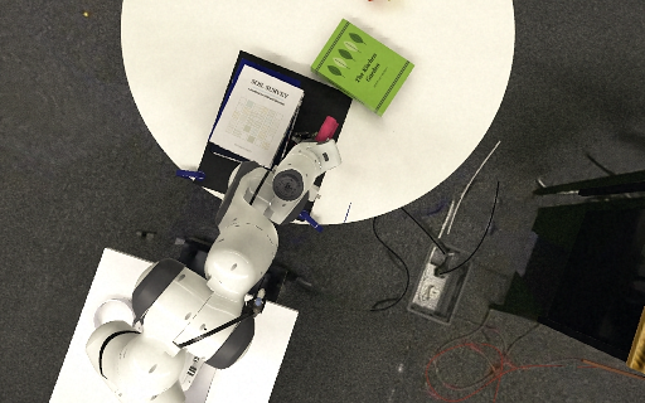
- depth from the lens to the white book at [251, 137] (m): 1.31
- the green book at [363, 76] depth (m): 1.39
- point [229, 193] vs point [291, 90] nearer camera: point [229, 193]
